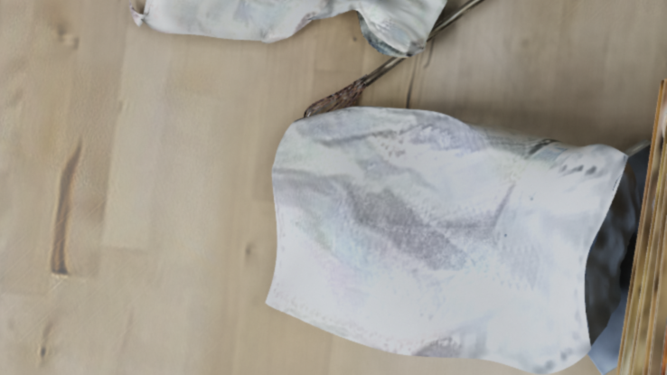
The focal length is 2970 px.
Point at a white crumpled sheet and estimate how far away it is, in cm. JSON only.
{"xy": [439, 276], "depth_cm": 195.0}
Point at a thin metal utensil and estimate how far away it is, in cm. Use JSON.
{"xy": [382, 69], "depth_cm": 206.7}
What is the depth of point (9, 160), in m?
2.092
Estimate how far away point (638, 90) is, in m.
2.057
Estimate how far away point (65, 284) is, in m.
2.085
